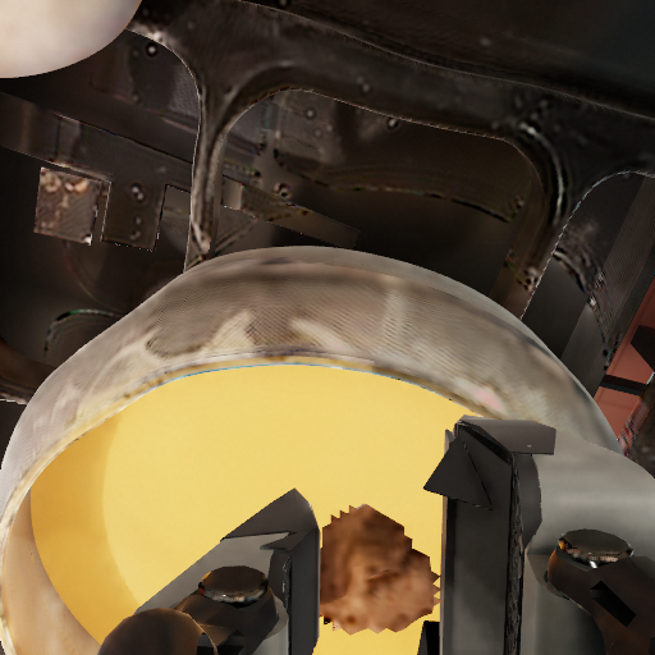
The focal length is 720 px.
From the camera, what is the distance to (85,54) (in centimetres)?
19.1

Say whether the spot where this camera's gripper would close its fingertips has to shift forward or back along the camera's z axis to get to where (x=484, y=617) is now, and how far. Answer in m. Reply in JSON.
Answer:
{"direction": "back", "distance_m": 0.033}

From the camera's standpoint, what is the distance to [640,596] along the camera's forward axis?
6.9cm

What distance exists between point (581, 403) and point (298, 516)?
102 mm

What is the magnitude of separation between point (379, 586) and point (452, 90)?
162 mm

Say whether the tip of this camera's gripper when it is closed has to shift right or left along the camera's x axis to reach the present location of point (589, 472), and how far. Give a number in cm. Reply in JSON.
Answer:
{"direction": "right", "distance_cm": 2.7}

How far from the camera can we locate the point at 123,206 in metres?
0.287

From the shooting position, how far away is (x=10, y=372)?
27.0cm

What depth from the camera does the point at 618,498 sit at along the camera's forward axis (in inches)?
3.56

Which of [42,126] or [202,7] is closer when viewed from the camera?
[202,7]

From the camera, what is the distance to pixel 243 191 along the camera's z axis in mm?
284

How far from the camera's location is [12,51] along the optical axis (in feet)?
0.582

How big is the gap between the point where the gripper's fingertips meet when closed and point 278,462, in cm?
9.6

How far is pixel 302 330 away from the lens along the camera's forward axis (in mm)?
164

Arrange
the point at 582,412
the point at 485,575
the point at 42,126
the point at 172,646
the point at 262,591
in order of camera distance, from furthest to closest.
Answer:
1. the point at 42,126
2. the point at 582,412
3. the point at 485,575
4. the point at 262,591
5. the point at 172,646

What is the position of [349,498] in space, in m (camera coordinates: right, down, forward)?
(0.007, 0.056, 0.236)

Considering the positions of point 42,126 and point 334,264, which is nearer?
point 334,264

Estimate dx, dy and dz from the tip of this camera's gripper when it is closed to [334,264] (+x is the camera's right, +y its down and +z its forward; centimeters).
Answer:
(-0.5, -5.8, 5.4)

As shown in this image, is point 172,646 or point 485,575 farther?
point 485,575

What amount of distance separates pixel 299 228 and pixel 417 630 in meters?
0.160

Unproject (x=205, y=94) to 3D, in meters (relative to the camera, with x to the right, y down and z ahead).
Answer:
(-0.038, -0.073, 0.222)

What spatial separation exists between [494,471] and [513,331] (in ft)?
0.311

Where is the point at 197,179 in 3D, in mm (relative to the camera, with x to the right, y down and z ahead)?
(-42, -48, 231)

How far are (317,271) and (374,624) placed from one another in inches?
3.55

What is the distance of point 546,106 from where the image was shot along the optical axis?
0.231 metres

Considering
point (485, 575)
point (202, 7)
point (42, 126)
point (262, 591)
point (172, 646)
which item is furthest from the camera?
point (42, 126)
